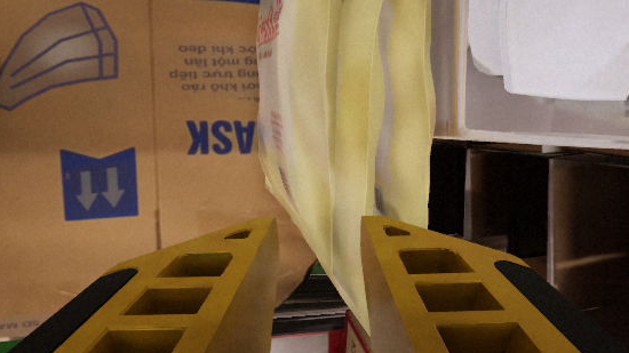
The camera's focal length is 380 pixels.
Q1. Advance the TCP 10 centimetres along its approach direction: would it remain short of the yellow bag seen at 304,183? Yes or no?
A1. No.

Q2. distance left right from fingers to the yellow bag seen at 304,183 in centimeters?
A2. 0.7 centimetres to the left or so.

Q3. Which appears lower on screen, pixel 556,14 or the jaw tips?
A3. The jaw tips are lower in the photo.

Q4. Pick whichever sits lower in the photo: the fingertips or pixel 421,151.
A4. In the photo, the fingertips appear lower than pixel 421,151.

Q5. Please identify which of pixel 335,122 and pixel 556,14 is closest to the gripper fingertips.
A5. Pixel 335,122 — that one's closer.

